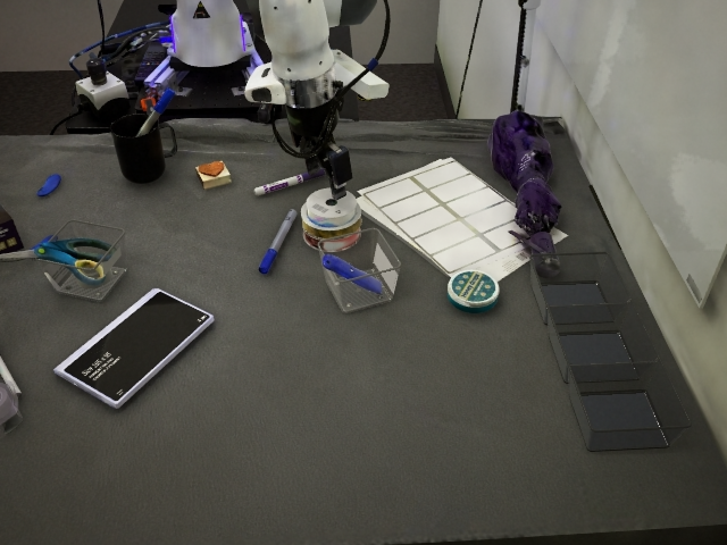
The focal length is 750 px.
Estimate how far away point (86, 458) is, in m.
0.92
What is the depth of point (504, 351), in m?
1.06
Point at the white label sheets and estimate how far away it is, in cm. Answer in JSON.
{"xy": [453, 226], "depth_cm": 127.2}
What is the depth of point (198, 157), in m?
1.43
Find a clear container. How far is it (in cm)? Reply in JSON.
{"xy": [89, 283], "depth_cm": 109.4}
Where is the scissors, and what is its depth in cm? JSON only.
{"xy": [53, 252], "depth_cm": 109.9}
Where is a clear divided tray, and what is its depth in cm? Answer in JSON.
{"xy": [619, 363], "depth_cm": 97.8}
